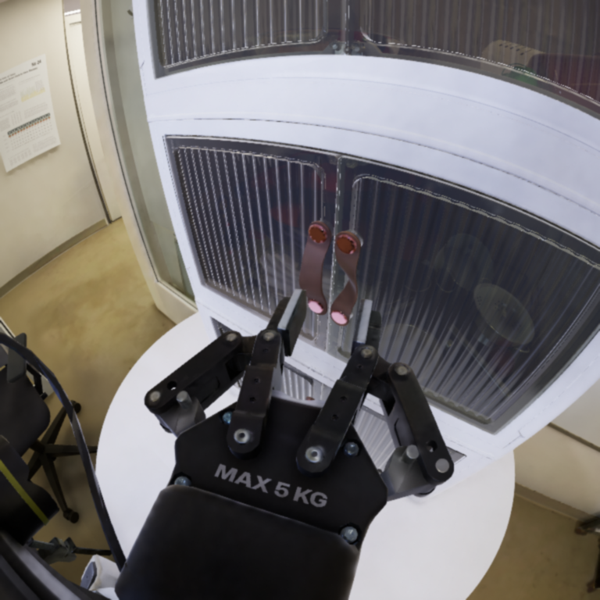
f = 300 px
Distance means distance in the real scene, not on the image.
Q1. What is the Euclidean distance between point <185, 313> and point <285, 123>? Spell it out.
A1. One thousand four hundred forty-four millimetres

Q2. Camera distance of point <192, 280>? Spell it out.
A2. Four hundred four millimetres

Q3. Tell me the distance between the camera and point <185, 313>. Spell it out.
A3. One thousand four hundred eighty-two millimetres

Q4. From this vantage point, how far off is point <498, 573>? Spell it out.
A4. Six hundred sixty-nine millimetres

Q5. How much farther off is point <285, 123> than point <391, 77>? Spell it out.
A5. Fifty-four millimetres

Q6. Out of point <154, 276> and point <177, 444>, which is closer in?
A6. Point <177, 444>

